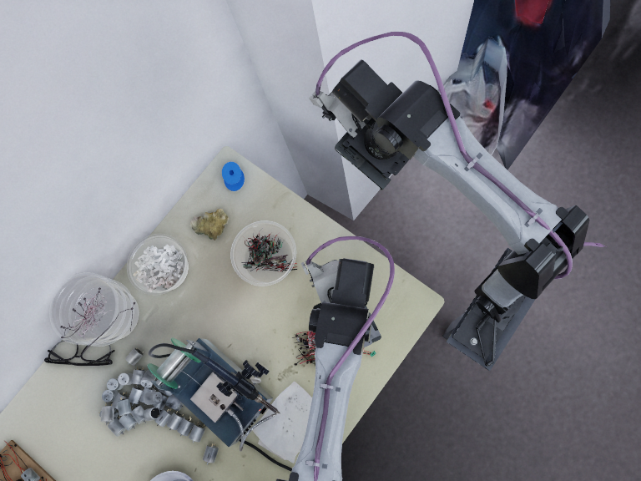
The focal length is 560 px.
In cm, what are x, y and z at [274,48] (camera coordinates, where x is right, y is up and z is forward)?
(-8.5, 35.3, 102.1)

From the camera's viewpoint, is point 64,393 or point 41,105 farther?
point 64,393

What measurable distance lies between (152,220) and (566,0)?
1546 mm

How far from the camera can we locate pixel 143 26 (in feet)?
2.736

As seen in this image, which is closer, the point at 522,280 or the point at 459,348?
the point at 522,280

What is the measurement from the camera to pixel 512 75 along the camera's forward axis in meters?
1.789

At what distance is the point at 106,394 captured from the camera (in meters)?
1.123

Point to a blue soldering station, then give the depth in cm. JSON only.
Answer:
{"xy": [214, 389], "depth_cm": 103.6}

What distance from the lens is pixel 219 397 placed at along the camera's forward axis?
3.384 ft

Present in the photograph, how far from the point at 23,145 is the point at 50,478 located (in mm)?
706

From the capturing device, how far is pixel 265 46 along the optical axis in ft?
3.396

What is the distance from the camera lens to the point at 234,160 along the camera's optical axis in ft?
4.076

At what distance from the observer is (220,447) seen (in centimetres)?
110.2

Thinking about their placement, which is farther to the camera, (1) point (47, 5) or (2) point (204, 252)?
(2) point (204, 252)

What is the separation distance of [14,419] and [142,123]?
690 millimetres

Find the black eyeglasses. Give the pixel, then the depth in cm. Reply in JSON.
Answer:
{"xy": [62, 354], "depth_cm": 116.1}

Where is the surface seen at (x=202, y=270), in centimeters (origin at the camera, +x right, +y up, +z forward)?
(-25.3, -6.5, 119.1)

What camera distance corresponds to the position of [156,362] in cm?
115.6

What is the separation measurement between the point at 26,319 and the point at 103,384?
0.700ft
